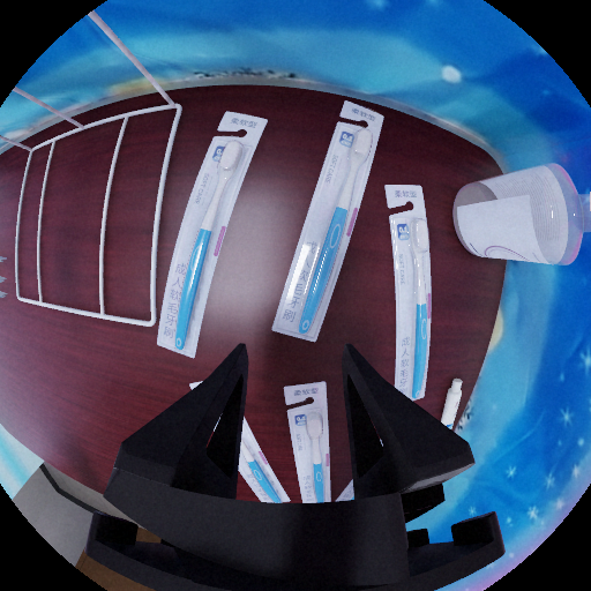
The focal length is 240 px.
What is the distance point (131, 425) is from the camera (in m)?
0.216

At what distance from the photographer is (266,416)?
222 mm

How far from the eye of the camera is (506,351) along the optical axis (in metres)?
0.204

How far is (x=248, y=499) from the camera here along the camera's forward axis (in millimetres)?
249

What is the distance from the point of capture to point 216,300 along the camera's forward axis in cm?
19.8

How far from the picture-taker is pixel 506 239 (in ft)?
0.446

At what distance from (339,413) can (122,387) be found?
24.0 centimetres

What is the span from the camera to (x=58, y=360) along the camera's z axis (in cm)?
19.6

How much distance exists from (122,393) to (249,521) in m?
0.263

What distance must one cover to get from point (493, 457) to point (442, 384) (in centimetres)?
12.3

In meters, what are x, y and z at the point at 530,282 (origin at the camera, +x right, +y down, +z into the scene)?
(0.256, -0.014, 0.174)

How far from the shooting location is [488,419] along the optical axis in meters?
0.202

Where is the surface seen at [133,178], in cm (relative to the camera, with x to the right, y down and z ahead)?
(-15.1, -10.9, 17.1)

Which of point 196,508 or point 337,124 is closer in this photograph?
point 196,508

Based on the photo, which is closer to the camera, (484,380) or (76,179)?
(76,179)

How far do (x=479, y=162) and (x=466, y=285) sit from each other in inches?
5.75
